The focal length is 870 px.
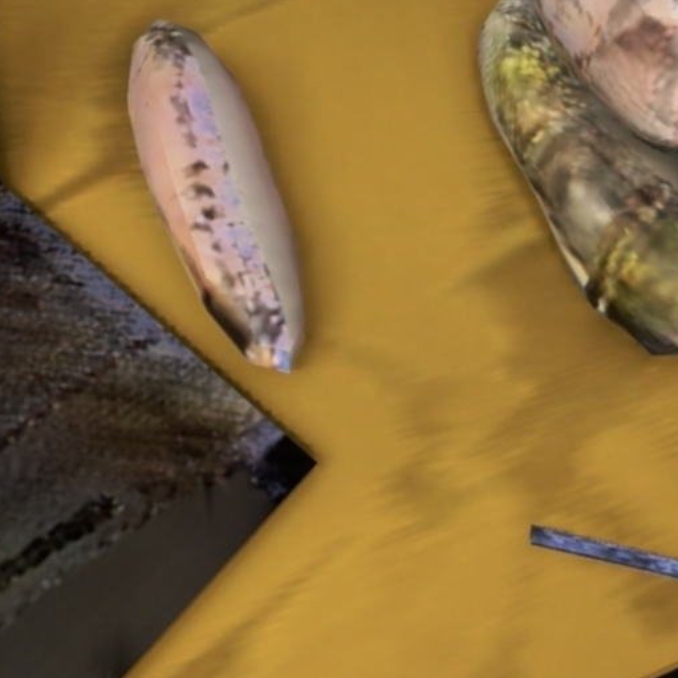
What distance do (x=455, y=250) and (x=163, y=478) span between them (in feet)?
0.663

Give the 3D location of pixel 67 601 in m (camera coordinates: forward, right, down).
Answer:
(0.320, -0.101, 0.097)

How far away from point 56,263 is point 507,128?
0.251 metres

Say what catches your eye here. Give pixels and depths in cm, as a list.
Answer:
- pen [657, 564]: 39.6 cm

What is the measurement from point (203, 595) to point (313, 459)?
0.071m

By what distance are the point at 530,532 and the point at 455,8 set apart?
0.346 metres

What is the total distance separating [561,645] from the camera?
14.55 inches

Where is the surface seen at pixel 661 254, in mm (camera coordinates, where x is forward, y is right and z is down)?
(419, 153, -40)

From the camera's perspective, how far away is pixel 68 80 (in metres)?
0.459

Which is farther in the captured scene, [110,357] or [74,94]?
[74,94]

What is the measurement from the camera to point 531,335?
1.466 feet

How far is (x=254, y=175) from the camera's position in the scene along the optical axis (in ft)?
1.331

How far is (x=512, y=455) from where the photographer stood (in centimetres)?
40.9

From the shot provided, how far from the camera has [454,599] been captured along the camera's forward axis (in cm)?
36.8

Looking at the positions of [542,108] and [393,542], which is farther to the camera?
[542,108]

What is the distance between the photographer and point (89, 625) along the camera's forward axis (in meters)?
0.318

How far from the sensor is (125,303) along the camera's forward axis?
387mm

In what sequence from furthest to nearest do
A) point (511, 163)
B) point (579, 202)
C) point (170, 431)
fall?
point (511, 163) > point (579, 202) > point (170, 431)
